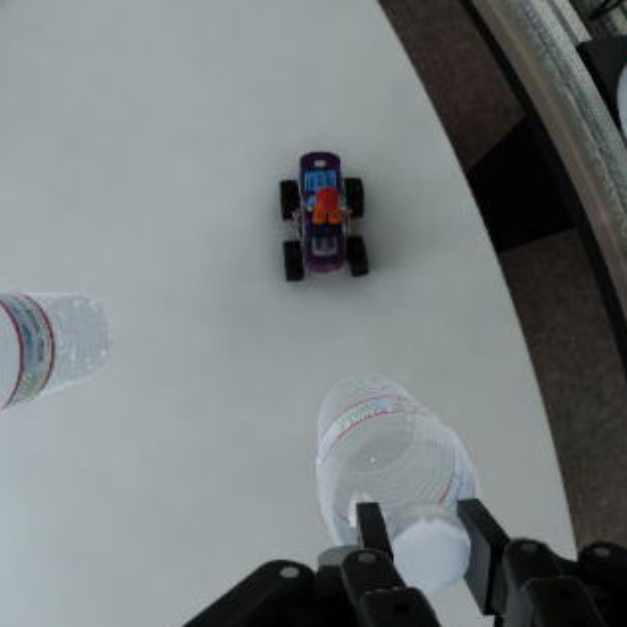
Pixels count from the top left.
Point [68, 483] is how far from the camera? Answer: 35.3 centimeters
Any idea how far point [556, 252] is from the water bottle located at [355, 461]? Answer: 109.1 centimeters
In this picture, how far from the camera is the purple toy car located at [331, 252]? Answer: 31.2 centimeters
How far away does the water bottle located at [355, 461] sit from the point where this was shot? Answer: 17.2 centimeters
Tell me the distance from the viewpoint to point [556, 252]. Answer: 110.4 centimeters
Taking depth into account, what's the distance between point [204, 533] and the purple toy car located at [331, 252]? Answer: 21.9 centimeters
Give me the range from the camera to point [414, 527]. Answer: 13.6 centimeters
